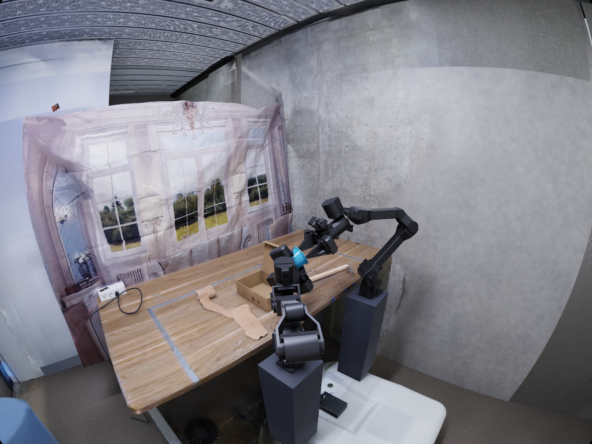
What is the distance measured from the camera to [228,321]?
0.867 metres

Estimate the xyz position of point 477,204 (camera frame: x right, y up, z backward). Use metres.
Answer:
(0.922, 0.091, -1.062)

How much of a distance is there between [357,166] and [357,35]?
0.848 m

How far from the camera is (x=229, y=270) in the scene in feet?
4.172

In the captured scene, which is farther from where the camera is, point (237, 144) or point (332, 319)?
point (332, 319)

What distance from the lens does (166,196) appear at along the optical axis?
3.523 ft

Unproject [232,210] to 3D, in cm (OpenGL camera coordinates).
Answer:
(-37.2, 6.9, -146.0)

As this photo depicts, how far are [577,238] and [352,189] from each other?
4.541 feet

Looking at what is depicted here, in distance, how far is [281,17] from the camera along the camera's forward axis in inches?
51.96

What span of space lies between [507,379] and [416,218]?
1.260 metres

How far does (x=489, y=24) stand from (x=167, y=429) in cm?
265.5

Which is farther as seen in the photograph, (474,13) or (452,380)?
(452,380)

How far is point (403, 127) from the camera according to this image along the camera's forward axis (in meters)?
1.249

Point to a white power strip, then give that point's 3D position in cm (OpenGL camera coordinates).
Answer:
(108,292), at (-86.1, -32.4, -91.2)

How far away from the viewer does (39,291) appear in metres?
1.070

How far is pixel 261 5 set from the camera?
1151 mm

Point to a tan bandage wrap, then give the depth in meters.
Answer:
[247, 321], 0.867 meters

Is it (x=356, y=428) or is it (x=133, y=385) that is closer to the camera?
(x=133, y=385)

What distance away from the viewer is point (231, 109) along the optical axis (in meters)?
1.298
